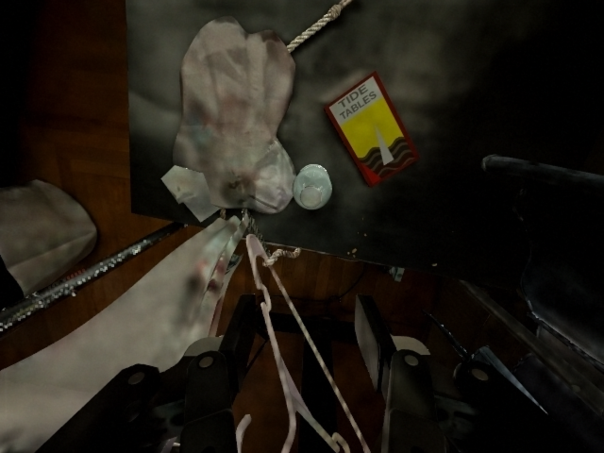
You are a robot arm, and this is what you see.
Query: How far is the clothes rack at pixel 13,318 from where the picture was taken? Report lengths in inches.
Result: 10.1 inches
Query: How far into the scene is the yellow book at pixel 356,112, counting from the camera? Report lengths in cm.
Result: 45.7 centimeters
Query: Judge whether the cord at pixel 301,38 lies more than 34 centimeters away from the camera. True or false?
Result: True
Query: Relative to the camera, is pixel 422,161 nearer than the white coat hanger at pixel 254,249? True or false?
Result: False
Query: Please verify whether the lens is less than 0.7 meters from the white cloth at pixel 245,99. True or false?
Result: True
